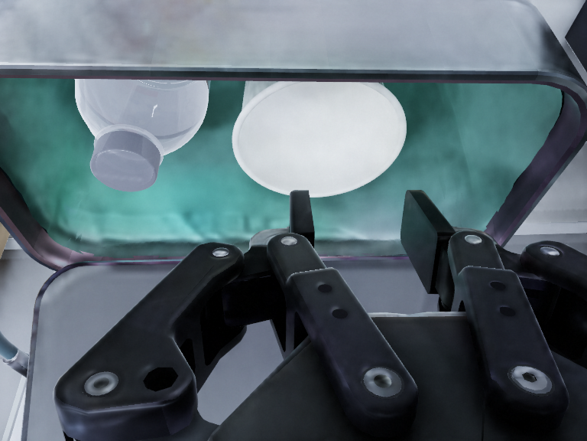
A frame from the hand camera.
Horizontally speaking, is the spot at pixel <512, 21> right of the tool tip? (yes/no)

yes

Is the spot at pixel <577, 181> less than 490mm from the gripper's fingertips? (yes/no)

yes

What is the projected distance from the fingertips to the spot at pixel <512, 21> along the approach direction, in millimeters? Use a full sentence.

The approach-axis offset between the TCP and the spot at pixel <512, 21> is 17mm.

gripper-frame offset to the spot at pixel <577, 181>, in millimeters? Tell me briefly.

You'd move 268mm right, 90mm down and 250mm forward.

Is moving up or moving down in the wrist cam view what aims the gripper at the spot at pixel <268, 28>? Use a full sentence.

For pointing at the spot at pixel <268, 28>, the required shift in the wrist image is up.

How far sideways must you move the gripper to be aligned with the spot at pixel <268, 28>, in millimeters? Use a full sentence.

Compared with the fingertips, the spot at pixel <268, 28> sits off to the side by 31mm left.

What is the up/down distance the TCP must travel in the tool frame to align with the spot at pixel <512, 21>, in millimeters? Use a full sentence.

For the arm to point straight at the spot at pixel <512, 21>, its up/down shift in the gripper's own frame is 65mm up.

